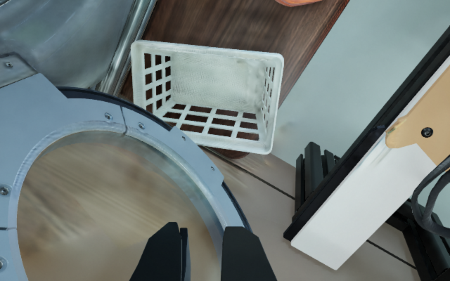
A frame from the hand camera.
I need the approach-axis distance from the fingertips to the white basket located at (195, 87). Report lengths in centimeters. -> About 29.2 cm.
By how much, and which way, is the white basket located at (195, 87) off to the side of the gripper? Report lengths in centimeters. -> Left 2.7 cm.
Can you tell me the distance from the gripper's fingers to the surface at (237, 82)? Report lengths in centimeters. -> About 29.8 cm.
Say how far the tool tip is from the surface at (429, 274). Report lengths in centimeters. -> About 40.6 cm.
